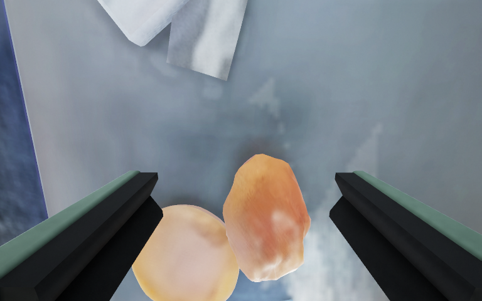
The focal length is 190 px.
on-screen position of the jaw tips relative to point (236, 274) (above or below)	Above.
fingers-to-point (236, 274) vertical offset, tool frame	9.6 centimeters down.
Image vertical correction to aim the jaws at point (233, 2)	Up.
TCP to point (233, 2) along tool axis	3.9 centimeters.
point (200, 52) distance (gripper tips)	8.3 centimeters.
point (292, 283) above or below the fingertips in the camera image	Below.
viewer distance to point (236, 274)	15.1 centimeters.
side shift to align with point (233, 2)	0.7 centimeters to the left.
